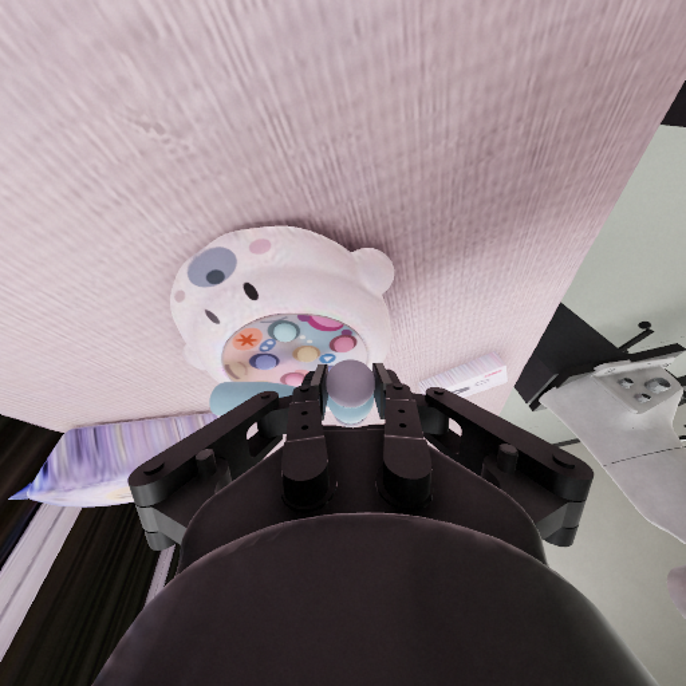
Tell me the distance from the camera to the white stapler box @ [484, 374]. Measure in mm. ~336 mm.
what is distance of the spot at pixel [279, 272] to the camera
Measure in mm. ~161 mm.
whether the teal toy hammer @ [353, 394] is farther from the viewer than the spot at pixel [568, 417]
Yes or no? No.
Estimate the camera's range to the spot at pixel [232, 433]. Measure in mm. ~85 mm.
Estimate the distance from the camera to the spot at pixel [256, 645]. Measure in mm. ~18 mm.
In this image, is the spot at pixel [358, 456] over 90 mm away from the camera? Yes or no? No.
